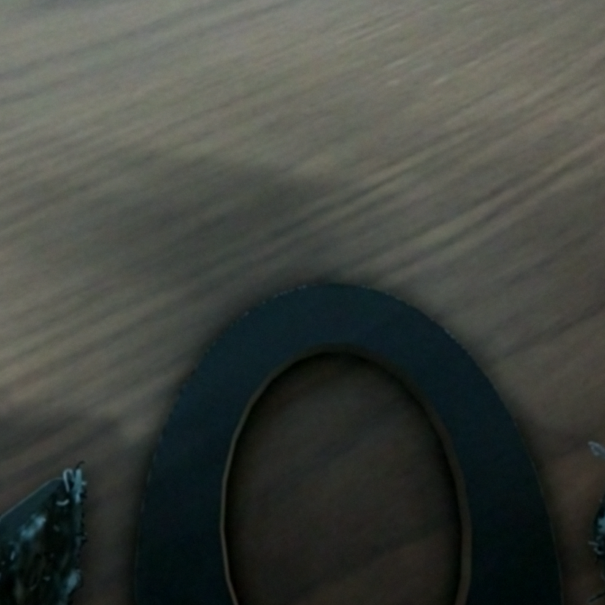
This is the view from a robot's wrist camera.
Prompt: From the camera, how far is the surface at column 396, row 94, in mm?
Response: From the viewpoint of this photo, the surface at column 396, row 94 is 169 millimetres away.

Prompt: closer one? the surface at column 503, row 539 / the surface at column 410, row 24
Response: Measured from the camera, the closer of the surface at column 503, row 539 and the surface at column 410, row 24 is the surface at column 503, row 539.

Prompt: Given 300 millimetres, is the surface at column 517, row 109 nearer the camera than that?
Response: Yes

Prompt: From where this photo was taken, how far away is the surface at column 182, row 93, in mm?
Response: In camera coordinates, the surface at column 182, row 93 has a depth of 167 millimetres.

